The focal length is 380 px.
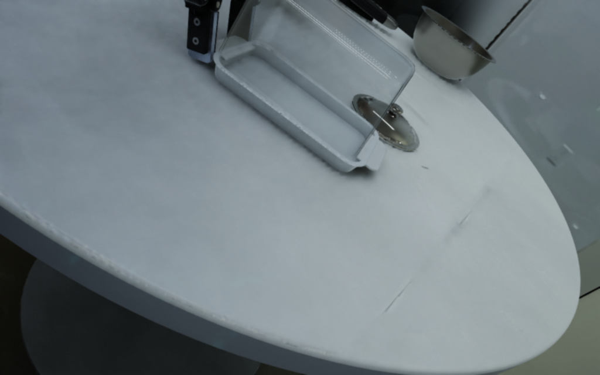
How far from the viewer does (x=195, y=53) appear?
1.054ft

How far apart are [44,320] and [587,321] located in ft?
3.899

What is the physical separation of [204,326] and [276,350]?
0.127 ft

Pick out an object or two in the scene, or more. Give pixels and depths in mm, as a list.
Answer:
- clear rectangular container (347, 92): 288 mm
- steel bowl (449, 41): 694 mm

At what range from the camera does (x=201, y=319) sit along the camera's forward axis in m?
0.180

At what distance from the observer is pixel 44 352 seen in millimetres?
756

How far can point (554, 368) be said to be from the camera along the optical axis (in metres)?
0.907

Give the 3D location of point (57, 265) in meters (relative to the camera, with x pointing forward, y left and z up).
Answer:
(0.179, 0.115, -0.037)

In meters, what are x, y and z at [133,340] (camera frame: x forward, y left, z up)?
(0.847, 0.375, -0.345)

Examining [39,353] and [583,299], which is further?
[583,299]

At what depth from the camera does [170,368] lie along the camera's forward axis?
0.848 m

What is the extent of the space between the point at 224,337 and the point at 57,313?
2.674 ft

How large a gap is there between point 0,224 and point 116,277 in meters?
0.061

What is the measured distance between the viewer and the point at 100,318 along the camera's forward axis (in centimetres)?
84.5

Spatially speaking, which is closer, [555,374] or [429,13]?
[429,13]

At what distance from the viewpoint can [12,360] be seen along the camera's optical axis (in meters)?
0.736

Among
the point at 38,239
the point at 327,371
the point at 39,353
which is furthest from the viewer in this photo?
the point at 39,353

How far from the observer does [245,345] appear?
19.1 cm
